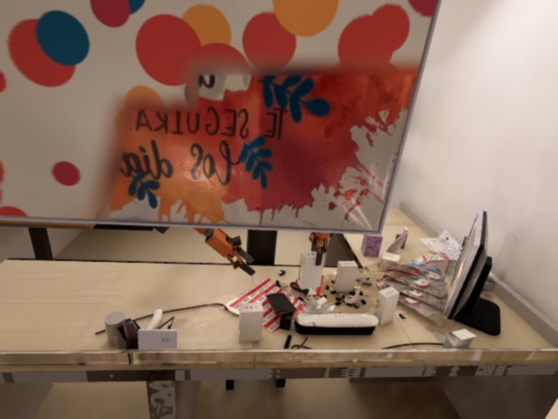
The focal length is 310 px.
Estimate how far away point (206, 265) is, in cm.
155.6
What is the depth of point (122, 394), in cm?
171.8
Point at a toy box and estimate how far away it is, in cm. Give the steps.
Pixel: (308, 279)
Edges: (299, 269), (322, 271)
Size in pixels = sqrt((322 - 299)^2 + (271 - 269)^2) = 23 px
Real size: about 8.8 cm
Distance = focal length * real size / size in pixels = 310 * 8.8 / 23 = 118.6 cm
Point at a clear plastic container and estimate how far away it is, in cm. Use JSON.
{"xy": [365, 285], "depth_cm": 148.1}
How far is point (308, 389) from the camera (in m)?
1.84
